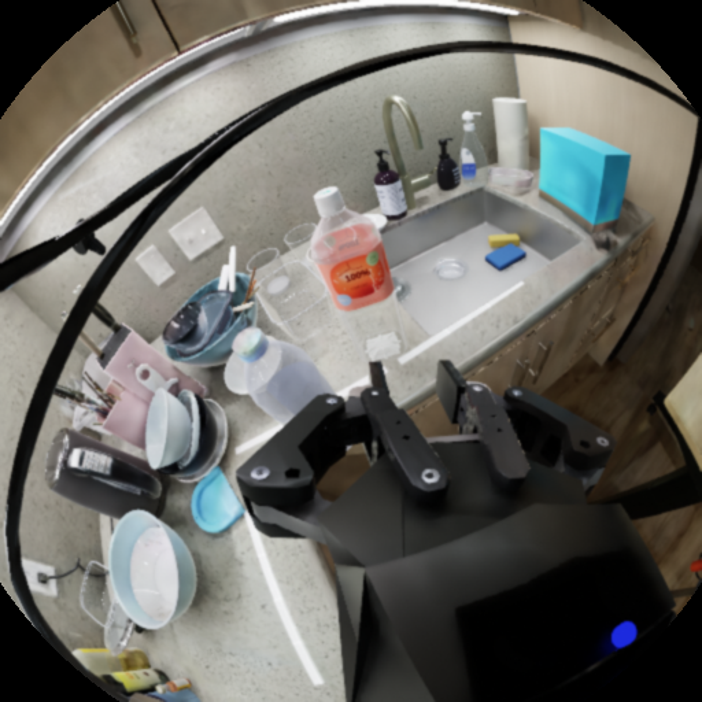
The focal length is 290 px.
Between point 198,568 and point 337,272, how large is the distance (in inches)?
21.59

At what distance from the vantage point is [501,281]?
2.408ft

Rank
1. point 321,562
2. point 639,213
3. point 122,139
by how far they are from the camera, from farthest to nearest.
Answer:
point 639,213 > point 122,139 > point 321,562

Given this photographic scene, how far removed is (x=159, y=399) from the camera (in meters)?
0.476

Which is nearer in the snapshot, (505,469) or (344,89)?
(505,469)

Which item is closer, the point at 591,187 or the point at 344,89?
the point at 591,187

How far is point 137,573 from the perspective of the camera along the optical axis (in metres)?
0.327

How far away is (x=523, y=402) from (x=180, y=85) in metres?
0.851

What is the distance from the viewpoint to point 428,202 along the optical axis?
0.801 meters

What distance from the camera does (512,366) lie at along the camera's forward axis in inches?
25.31

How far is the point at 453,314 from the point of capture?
718 millimetres

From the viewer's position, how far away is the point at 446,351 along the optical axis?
485 mm

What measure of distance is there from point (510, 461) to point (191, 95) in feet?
2.774

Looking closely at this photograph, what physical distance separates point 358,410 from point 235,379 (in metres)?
0.481

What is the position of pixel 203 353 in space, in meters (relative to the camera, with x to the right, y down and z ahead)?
(-0.286, 0.004, 0.512)

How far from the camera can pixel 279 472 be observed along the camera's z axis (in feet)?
0.255

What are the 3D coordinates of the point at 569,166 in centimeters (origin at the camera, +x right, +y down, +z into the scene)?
(57.1, -48.2, 49.3)
